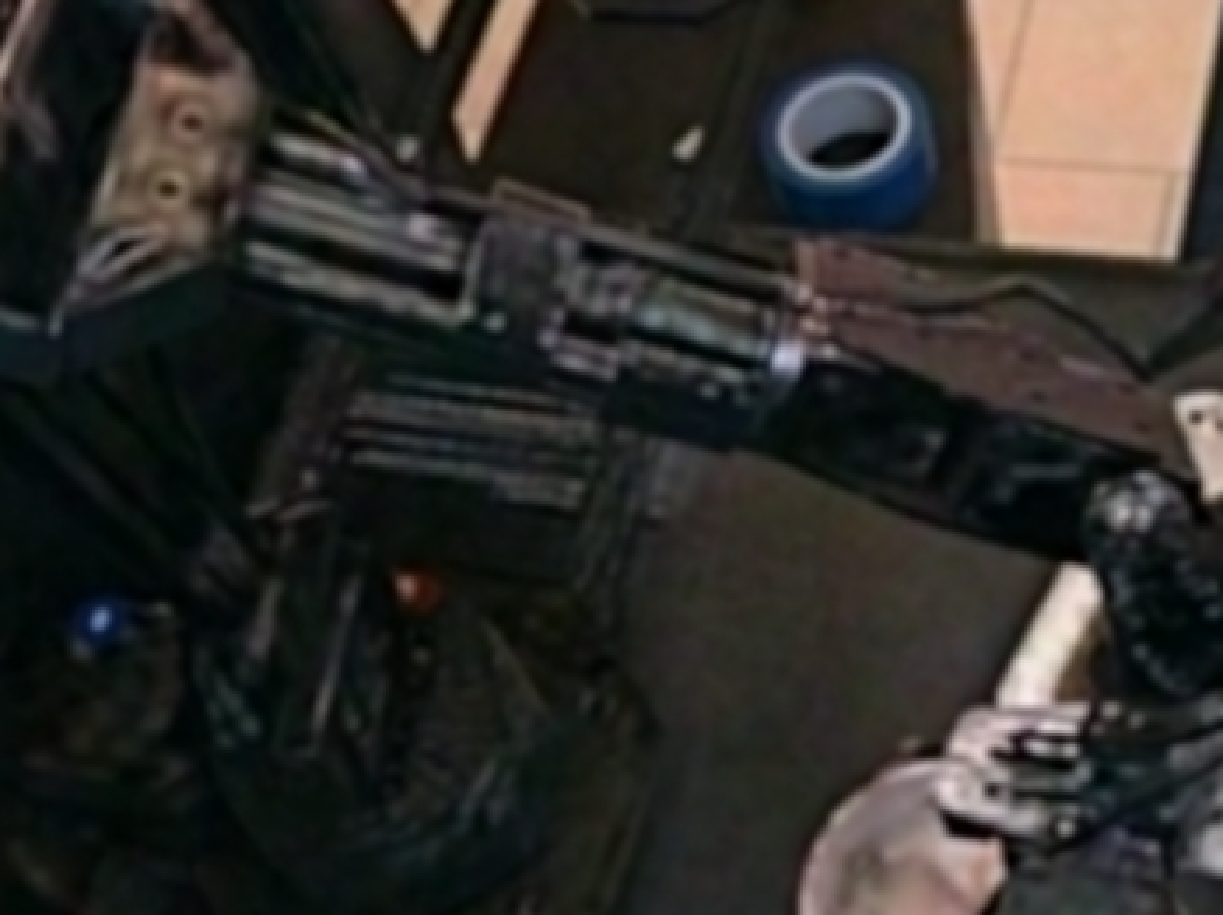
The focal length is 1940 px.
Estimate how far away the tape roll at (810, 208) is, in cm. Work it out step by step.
True size ≈ 9.9 cm
Edge pixels: (767, 164), (928, 137)
Apparent size = √((928 − 767)² + (164 − 137)²) = 163 px
Distance = focal length × true size / apparent size = 1940 × 9.9 / 163 = 117.8 cm
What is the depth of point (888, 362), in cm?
48.4
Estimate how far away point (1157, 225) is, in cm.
184.3
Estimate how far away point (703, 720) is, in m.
0.85
